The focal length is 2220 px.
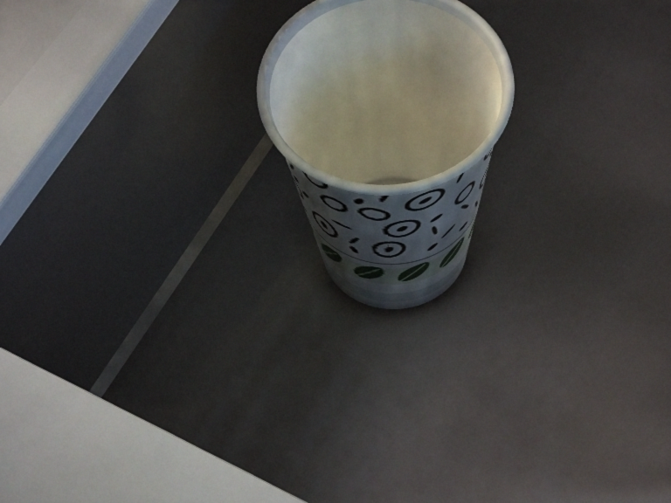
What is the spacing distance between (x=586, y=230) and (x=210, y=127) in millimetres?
154

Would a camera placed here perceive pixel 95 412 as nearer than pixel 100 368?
Yes

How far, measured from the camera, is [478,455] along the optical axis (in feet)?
2.703

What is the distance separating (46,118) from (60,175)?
0.033m

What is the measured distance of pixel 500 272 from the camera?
33.96 inches

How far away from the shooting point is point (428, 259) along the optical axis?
818 mm

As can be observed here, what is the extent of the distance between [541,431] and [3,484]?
0.253 metres

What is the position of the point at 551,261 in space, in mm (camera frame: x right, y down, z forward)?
(84, 4, 864)

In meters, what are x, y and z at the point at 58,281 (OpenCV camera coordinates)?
(-0.096, 0.010, 0.770)

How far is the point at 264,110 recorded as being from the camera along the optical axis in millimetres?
767

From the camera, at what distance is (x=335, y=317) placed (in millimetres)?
856

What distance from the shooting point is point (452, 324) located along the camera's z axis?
0.852m

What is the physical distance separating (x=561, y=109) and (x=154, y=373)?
7.82 inches

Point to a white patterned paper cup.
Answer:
(419, 80)

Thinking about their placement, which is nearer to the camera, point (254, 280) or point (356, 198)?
point (356, 198)

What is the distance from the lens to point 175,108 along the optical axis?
0.799m

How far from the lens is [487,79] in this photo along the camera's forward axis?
2.605 feet

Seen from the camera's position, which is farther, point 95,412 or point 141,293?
point 141,293
